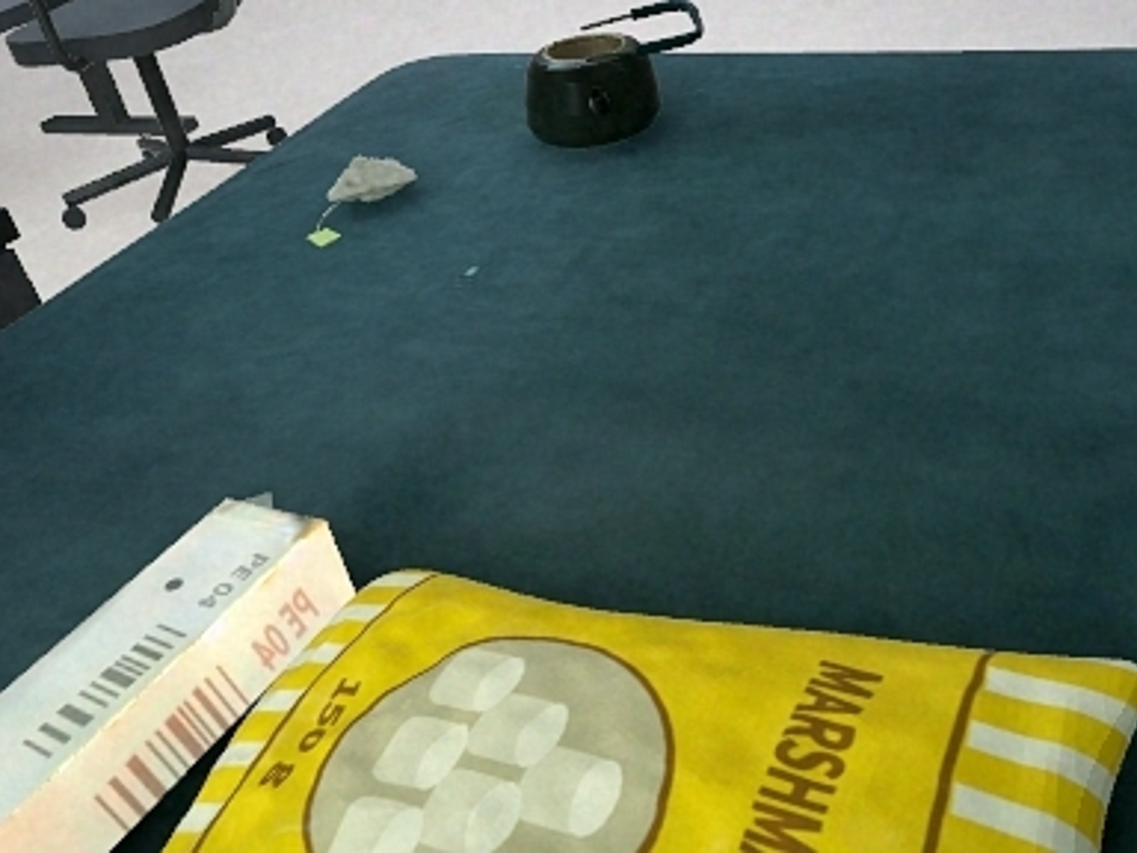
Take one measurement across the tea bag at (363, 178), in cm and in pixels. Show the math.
Real size ≈ 4.9 cm
Endpoints: (335, 183), (413, 171)
Size in the image = √((413 − 335)² + (183 − 171)²) = 79 px
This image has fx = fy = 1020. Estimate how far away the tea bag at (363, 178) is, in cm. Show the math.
Depth = focal length × real size ÷ size in the image = 1020 × 4.9 ÷ 79 = 63.3 cm
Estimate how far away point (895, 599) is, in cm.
33.5
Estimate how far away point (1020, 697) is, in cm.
27.1
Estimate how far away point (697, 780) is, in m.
0.247
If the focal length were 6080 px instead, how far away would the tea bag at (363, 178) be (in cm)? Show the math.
Depth = focal length × real size ÷ size in the image = 6080 × 4.9 ÷ 79 = 377.1 cm
